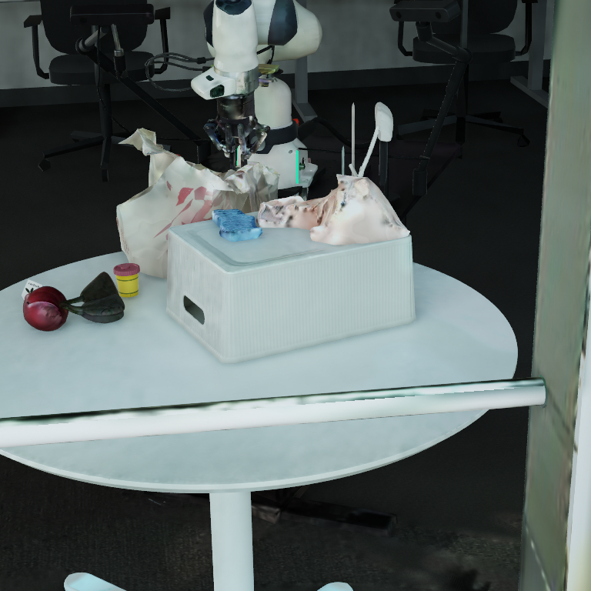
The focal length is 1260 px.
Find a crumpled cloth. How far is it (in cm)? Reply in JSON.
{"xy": [348, 220], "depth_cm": 215.8}
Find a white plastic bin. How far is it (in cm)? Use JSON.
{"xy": [260, 318], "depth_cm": 209.3}
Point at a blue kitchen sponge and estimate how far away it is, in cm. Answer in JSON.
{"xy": [231, 228], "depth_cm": 220.7}
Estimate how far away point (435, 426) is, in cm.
187.4
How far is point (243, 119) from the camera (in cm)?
249.1
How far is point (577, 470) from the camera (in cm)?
149.1
